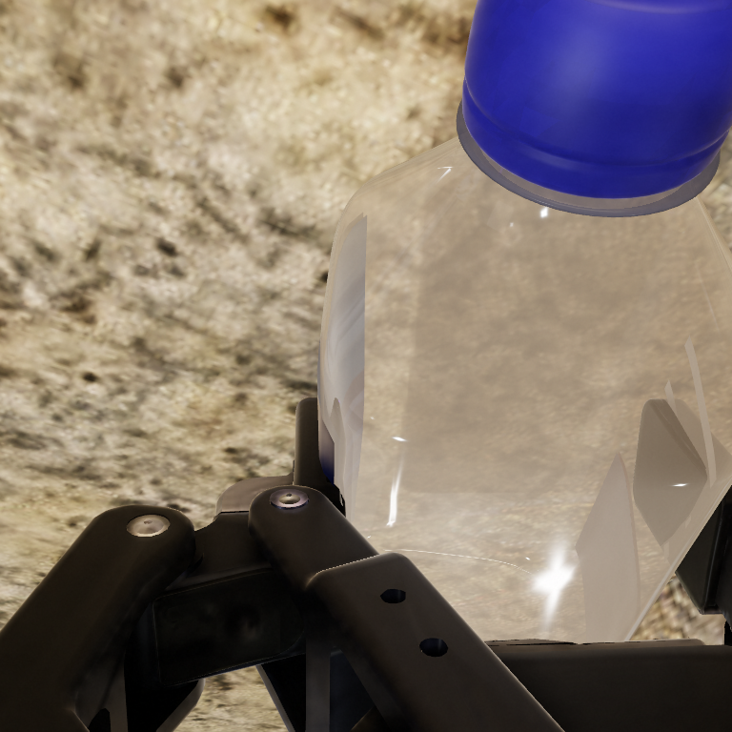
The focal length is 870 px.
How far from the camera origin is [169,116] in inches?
6.15

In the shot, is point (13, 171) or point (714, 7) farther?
point (13, 171)

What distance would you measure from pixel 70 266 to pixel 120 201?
2.2 centimetres

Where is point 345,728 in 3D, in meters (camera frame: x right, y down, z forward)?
(-0.002, 0.042, 0.099)

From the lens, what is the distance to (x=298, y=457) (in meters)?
0.139

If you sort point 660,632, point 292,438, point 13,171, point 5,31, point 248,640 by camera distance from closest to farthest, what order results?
point 248,640 → point 5,31 → point 13,171 → point 292,438 → point 660,632

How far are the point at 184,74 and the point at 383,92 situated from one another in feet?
0.114

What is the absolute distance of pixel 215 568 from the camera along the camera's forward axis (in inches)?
4.51

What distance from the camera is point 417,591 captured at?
0.093m

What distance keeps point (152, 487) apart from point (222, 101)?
12.9 centimetres

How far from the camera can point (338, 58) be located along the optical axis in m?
0.148

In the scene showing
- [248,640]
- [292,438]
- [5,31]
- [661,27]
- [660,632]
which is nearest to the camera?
[661,27]

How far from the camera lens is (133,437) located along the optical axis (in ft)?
0.753

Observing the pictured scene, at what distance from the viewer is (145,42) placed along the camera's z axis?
0.145 meters

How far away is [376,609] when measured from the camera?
0.090 metres

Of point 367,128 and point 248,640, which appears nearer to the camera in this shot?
point 248,640

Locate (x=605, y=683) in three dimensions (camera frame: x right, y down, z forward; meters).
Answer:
(0.025, 0.033, 0.090)

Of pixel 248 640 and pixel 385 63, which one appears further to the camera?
pixel 385 63

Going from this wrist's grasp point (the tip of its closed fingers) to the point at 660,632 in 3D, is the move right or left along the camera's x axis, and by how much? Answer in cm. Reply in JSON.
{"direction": "right", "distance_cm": 7.8}

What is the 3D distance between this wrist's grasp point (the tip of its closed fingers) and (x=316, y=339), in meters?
0.050

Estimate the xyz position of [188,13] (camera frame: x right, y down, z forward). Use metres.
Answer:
(-0.029, -0.057, 0.142)

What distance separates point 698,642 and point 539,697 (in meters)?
0.022

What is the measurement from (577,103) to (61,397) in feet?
0.543

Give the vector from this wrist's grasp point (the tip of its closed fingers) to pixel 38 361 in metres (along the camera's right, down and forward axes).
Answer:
(-0.100, -0.015, 0.034)

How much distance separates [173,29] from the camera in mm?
144

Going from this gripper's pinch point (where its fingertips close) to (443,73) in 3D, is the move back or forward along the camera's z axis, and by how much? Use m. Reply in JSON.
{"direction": "back", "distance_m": 0.020}

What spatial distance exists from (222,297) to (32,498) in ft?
0.335
